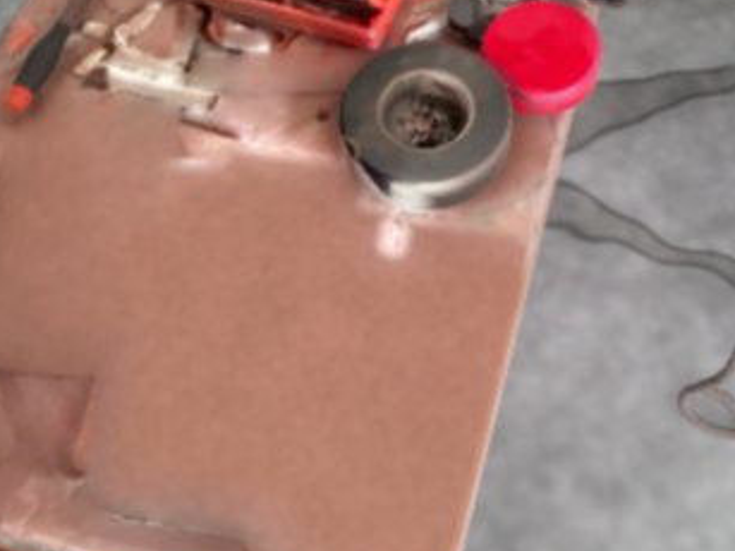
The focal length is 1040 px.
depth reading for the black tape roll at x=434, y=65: 47.9cm
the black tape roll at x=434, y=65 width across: 7.7cm
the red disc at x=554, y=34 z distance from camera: 49.3cm
